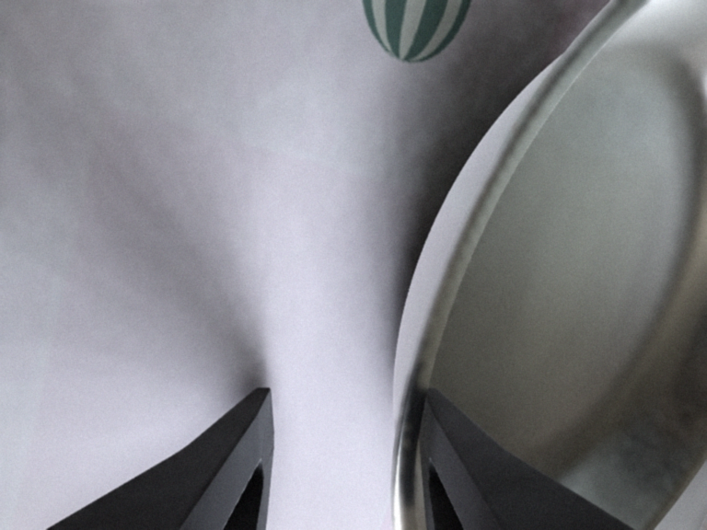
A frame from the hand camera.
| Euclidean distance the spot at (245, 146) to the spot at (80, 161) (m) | 0.026 |
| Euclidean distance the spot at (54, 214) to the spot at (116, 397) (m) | 0.034 |
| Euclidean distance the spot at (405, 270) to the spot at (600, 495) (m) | 0.131 |
